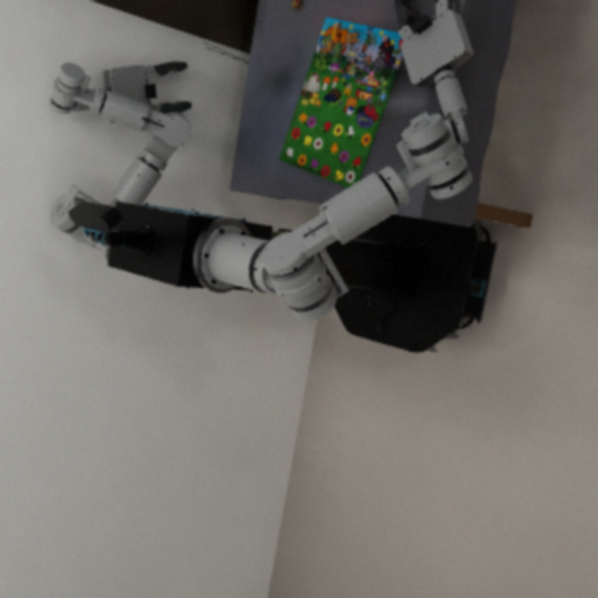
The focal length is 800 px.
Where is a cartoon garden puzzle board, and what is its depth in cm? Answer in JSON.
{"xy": [344, 142], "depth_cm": 221.2}
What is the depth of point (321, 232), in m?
1.61
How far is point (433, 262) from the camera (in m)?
2.52
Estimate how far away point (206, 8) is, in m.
2.52
